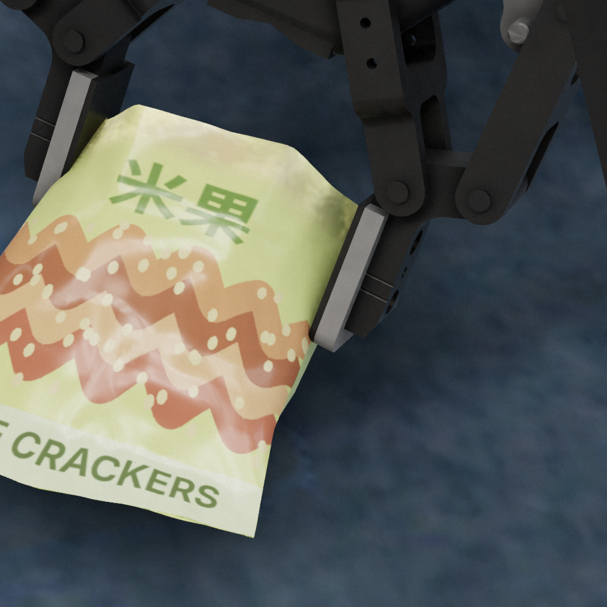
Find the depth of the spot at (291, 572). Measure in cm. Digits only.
58.0
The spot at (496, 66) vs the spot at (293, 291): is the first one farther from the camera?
Yep
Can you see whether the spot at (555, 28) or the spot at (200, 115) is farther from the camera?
spot at (200, 115)
